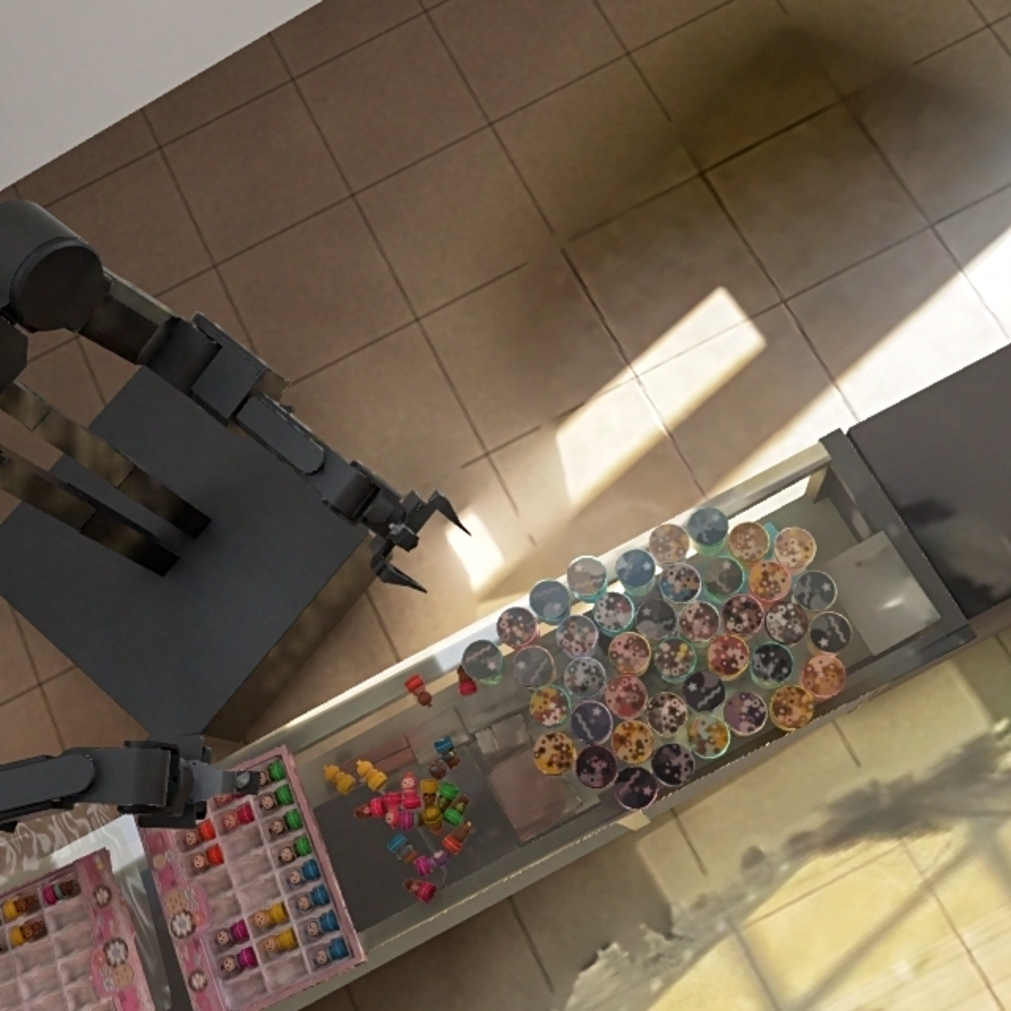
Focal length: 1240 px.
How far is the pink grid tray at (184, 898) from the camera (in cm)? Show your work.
Real size ≈ 21.1 cm
Edge pixels: (164, 916), (328, 856)
Size in the image = sqrt((328 - 164)^2 + (916 - 856)^2) = 175 px
Distance = focal length * real size / size in the image = 1240 * 21.1 / 175 = 149.5 cm
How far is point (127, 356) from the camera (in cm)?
163.7
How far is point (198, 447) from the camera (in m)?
2.436
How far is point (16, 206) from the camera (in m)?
1.436
